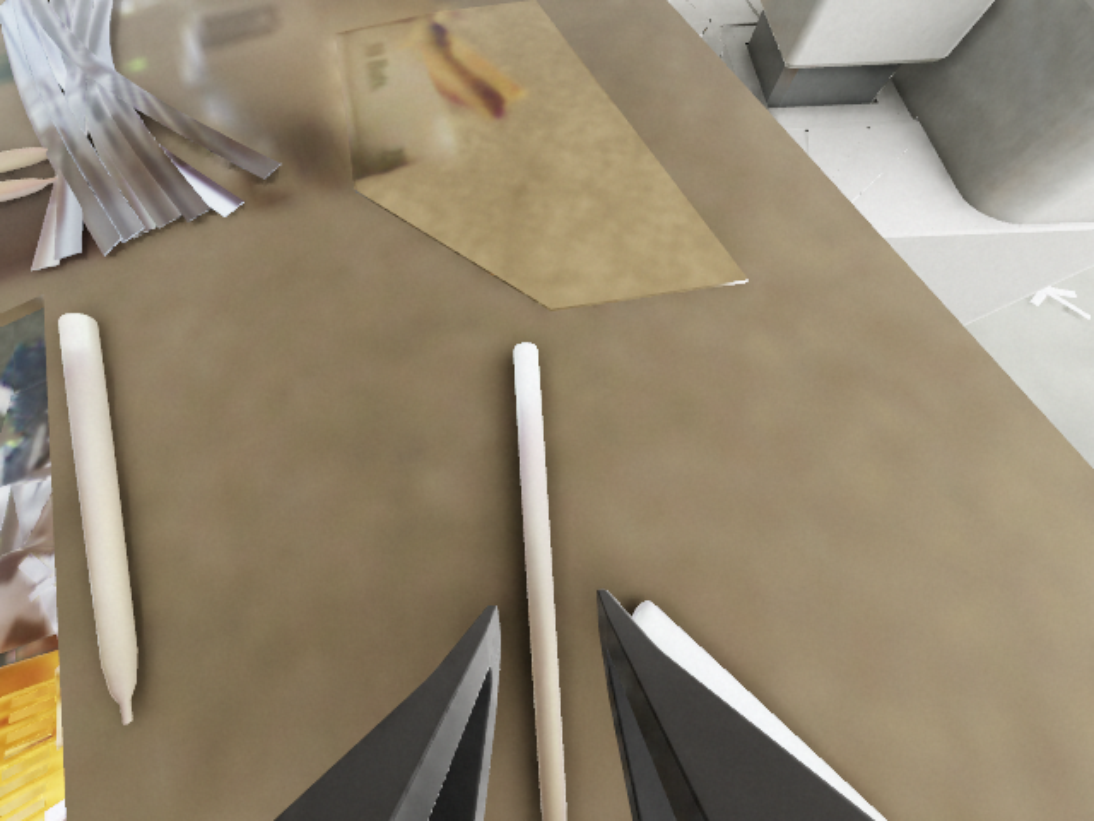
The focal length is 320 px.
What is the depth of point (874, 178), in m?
0.323
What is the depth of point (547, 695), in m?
0.114
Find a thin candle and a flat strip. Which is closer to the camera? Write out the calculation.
Thin candle: pixel (103, 522), depth ≈ 13.7 cm
Flat strip: pixel (103, 226), depth ≈ 19.4 cm
Compare the depths: 13.7 < 19.4
Closer to the camera: thin candle
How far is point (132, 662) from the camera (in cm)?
12.4
